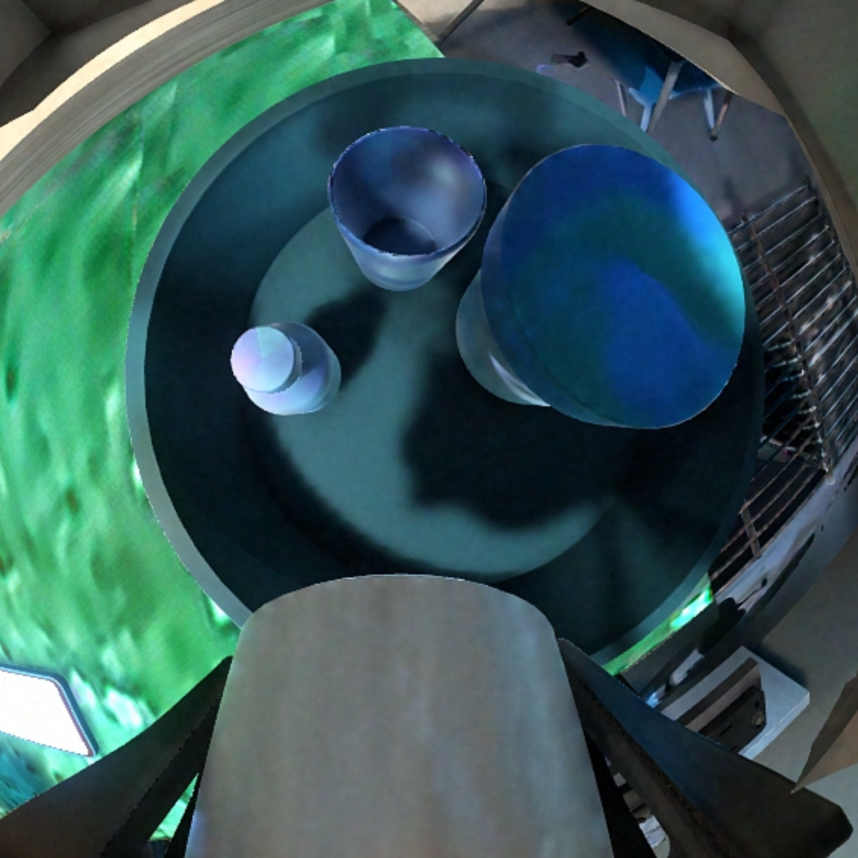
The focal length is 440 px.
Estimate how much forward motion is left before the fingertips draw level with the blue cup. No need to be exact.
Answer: 14 centimetres
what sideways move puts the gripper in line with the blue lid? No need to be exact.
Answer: Right 5 centimetres
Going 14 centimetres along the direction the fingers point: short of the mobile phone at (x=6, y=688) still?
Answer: No
